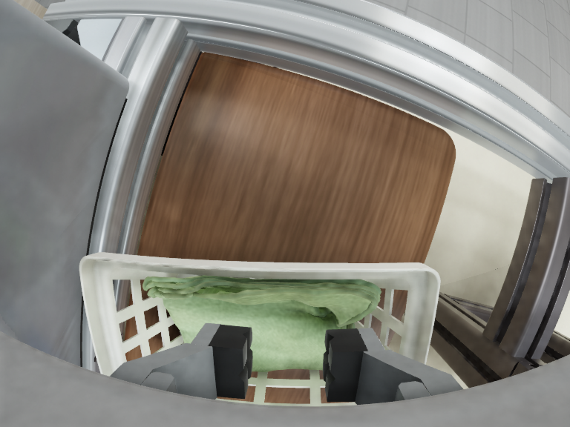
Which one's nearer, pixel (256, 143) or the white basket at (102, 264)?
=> white basket at (102, 264)
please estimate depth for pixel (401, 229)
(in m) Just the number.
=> 0.159
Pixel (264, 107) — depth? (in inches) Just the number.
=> 6.1
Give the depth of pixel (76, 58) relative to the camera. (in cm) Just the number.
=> 7.6
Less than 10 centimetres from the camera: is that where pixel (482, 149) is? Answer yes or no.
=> no
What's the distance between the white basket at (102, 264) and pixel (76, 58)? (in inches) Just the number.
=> 3.4
